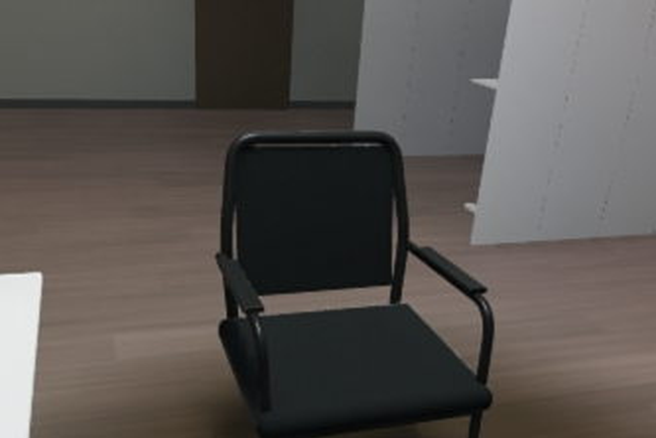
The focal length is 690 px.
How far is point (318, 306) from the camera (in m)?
2.88
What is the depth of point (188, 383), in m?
2.30
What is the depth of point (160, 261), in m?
3.20
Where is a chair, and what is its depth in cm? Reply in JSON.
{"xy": [312, 192], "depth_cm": 173.4}
